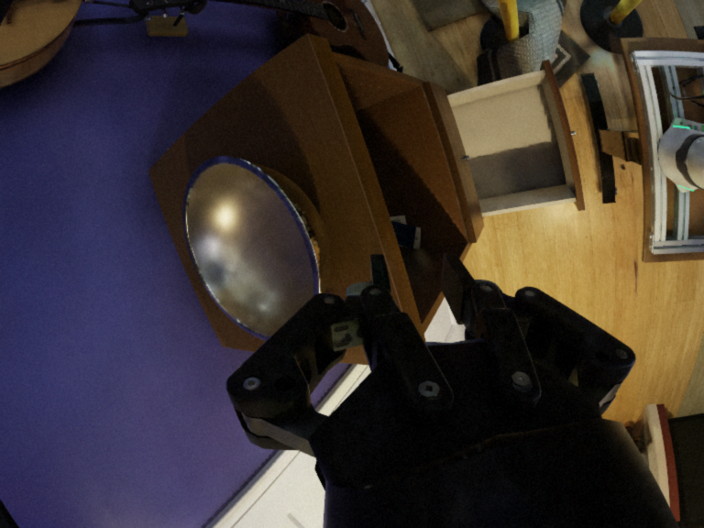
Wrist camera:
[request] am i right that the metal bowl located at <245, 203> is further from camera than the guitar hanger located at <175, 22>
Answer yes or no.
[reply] no
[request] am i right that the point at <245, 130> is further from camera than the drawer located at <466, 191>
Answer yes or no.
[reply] no
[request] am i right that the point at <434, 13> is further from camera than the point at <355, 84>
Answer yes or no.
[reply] yes
